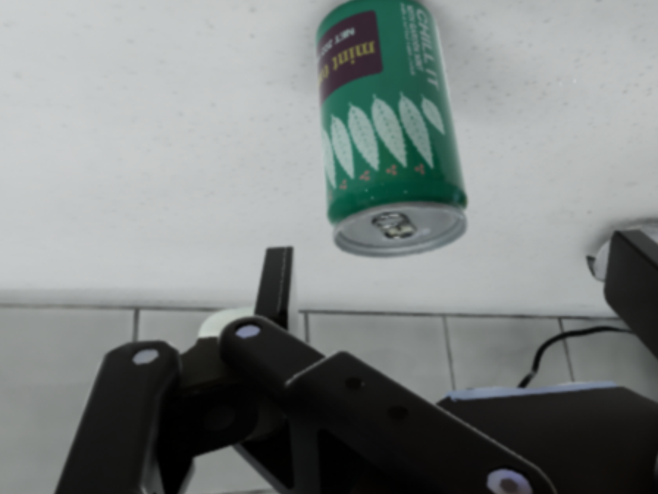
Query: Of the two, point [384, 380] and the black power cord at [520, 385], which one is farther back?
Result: black power cord at [520, 385]
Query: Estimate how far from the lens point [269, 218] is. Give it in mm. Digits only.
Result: 475
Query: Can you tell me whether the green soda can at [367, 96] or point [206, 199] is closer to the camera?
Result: green soda can at [367, 96]
